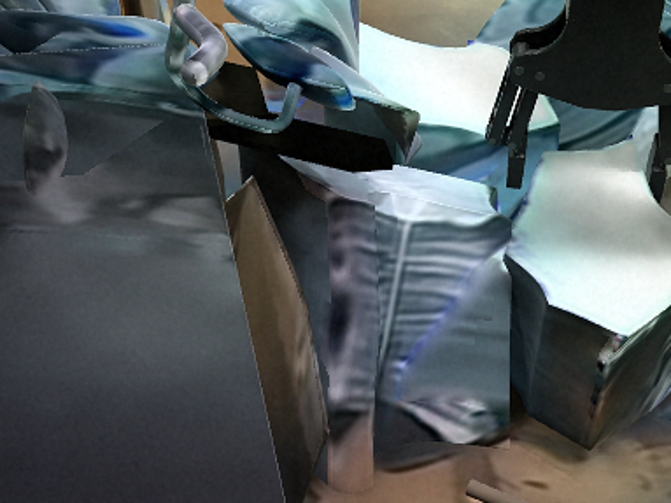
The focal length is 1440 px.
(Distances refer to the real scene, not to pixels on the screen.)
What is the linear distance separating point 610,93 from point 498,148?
3.25 inches

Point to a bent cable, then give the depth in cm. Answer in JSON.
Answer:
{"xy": [496, 502], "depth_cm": 66.4}

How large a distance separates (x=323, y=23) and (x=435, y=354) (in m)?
0.174

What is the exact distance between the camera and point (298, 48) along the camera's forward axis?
605 millimetres

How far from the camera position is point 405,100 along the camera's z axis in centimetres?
75.9

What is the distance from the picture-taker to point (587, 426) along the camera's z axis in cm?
69.0

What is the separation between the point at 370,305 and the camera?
0.657 m

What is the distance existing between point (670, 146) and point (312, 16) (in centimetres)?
19.7

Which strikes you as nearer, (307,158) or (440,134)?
(307,158)

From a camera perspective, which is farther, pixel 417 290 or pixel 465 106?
pixel 465 106

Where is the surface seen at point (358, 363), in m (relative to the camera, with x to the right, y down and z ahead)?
(0.010, 0.051, 0.661)

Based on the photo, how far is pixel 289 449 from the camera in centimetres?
54.7

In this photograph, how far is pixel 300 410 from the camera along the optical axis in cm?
53.5

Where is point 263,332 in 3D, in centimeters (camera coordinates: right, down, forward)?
(-3.0, 3.3, 59.3)

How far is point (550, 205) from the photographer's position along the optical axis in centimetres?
69.6

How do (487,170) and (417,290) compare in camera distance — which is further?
(487,170)

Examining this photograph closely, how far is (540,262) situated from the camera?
66.4cm

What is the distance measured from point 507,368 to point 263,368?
0.151 meters
